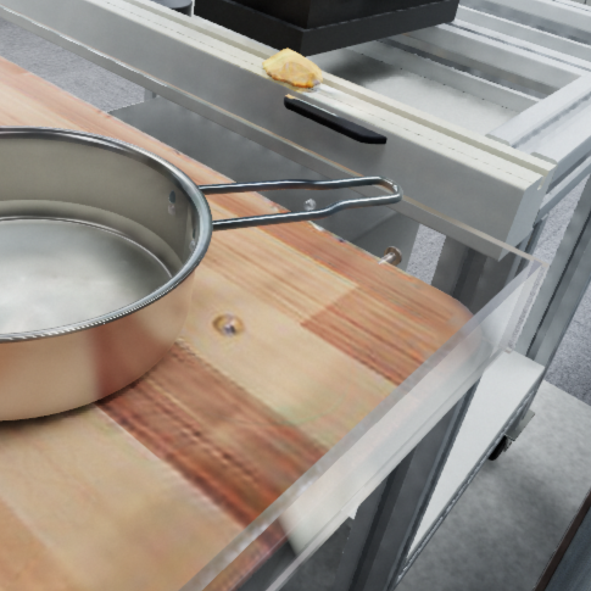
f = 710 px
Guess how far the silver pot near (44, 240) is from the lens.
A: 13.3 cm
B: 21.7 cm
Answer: B
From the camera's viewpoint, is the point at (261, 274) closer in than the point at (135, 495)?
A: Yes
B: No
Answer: B
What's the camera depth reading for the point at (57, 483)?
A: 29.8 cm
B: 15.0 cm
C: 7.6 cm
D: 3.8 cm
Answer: B
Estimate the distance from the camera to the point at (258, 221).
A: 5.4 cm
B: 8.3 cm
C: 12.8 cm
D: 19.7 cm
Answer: D
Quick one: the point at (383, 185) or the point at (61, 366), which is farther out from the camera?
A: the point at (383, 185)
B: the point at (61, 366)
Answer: A
